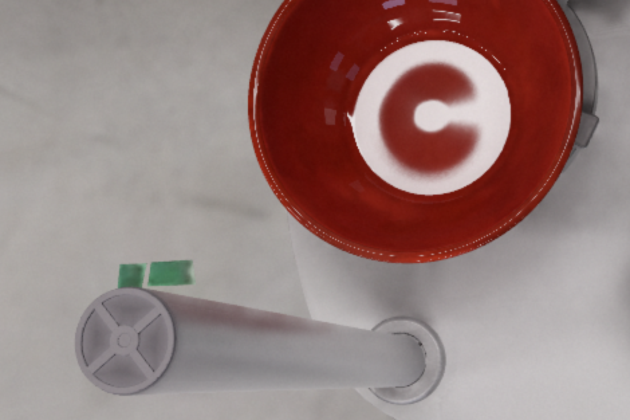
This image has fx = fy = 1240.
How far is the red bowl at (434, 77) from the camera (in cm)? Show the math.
True span ≈ 15.9 cm
Edge pixels: (248, 96), (583, 96)
Span in pixels = 583 - 248 = 335 px
Depth = focal length × true span / span in pixels = 1240 × 15.9 / 335 = 58.9 cm
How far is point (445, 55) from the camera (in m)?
0.634
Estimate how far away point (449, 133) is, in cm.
62.4
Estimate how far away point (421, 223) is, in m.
0.604
